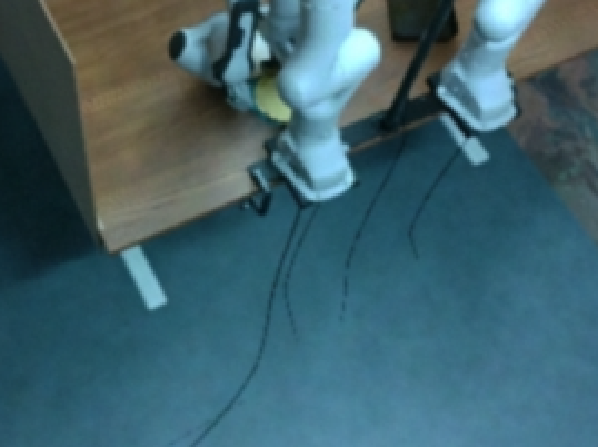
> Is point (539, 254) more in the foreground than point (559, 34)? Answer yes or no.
No
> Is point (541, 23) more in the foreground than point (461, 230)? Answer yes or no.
Yes
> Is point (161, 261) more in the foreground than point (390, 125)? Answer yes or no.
No
